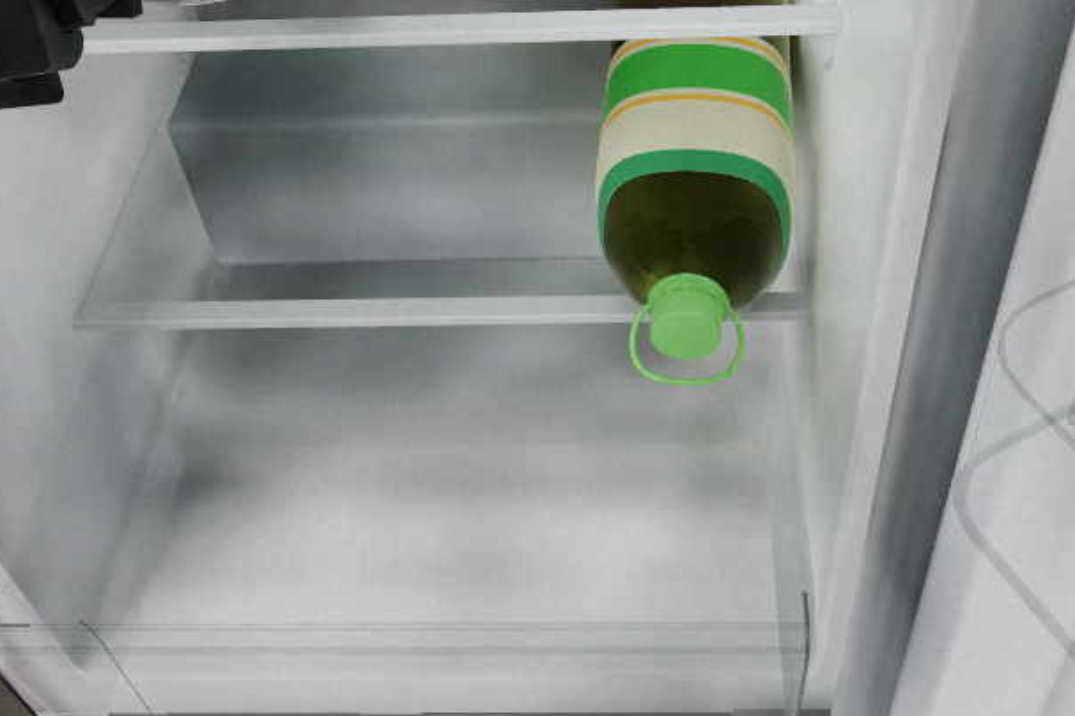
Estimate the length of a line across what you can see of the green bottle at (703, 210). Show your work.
Actual size ~ 9.8 cm
Opposite edges: (596, 210), (794, 210)
Apparent size = 794 - 596 = 198 px
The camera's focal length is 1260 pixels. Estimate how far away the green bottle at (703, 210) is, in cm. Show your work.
Depth = focal length * actual size / apparent size = 1260 * 9.8 / 198 = 62.4 cm
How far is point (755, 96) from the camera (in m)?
0.629
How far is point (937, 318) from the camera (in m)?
0.421
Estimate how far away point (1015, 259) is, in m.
0.312
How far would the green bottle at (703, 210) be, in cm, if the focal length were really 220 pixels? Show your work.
Depth = focal length * actual size / apparent size = 220 * 9.8 / 198 = 10.9 cm
